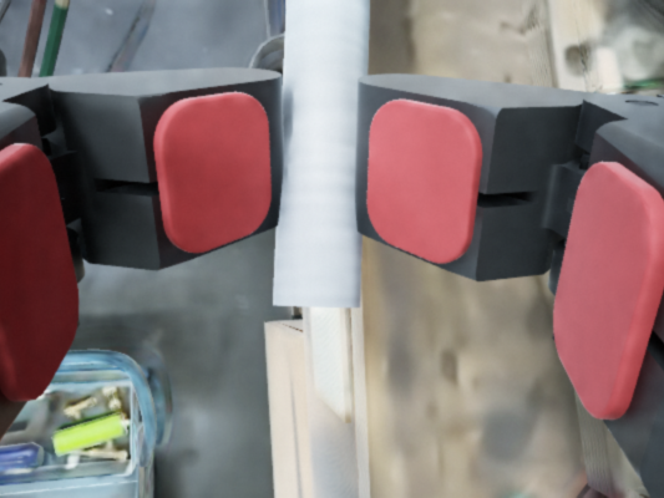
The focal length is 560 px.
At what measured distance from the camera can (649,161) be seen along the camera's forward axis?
72 mm

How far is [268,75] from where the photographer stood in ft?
0.457

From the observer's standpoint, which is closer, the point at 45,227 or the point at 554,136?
the point at 45,227

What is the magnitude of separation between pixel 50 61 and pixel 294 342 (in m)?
0.348

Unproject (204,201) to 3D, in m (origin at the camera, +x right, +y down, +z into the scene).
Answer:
(-0.028, -0.011, 0.126)

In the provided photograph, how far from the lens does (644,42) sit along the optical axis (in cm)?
23.7

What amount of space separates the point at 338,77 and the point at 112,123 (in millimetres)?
59

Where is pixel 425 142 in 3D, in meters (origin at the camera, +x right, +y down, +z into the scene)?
(0.020, -0.023, 0.118)

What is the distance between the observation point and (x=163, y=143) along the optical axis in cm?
11.4

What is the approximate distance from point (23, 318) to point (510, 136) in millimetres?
89

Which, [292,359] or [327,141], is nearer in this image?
[327,141]

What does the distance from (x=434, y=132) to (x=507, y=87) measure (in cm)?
2.8

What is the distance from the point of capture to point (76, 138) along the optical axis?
0.381 ft

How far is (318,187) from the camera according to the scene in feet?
0.467

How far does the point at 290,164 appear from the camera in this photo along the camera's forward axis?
0.146m

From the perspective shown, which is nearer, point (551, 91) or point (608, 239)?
point (608, 239)

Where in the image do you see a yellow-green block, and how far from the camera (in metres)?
(105, 432), 0.638 metres

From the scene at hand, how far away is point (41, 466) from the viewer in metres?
0.638
